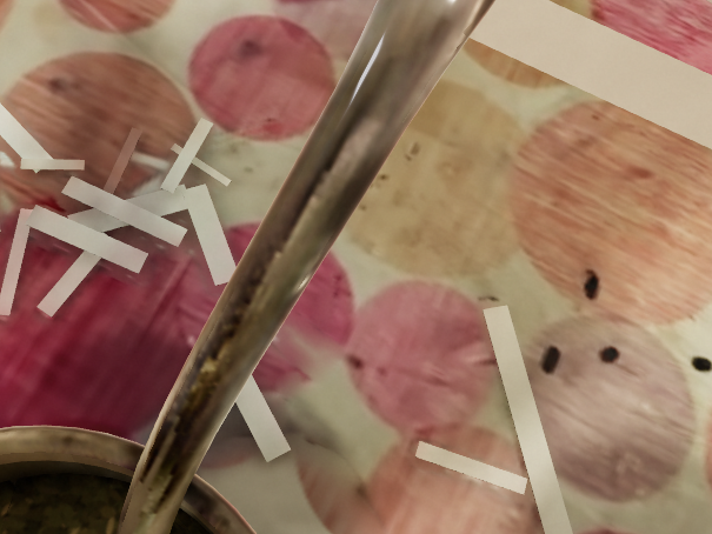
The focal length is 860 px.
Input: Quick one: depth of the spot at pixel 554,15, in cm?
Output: 28.7 centimetres
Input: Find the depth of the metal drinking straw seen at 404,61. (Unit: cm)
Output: 7.8 centimetres
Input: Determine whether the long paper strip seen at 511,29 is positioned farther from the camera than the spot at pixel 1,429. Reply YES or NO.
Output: YES
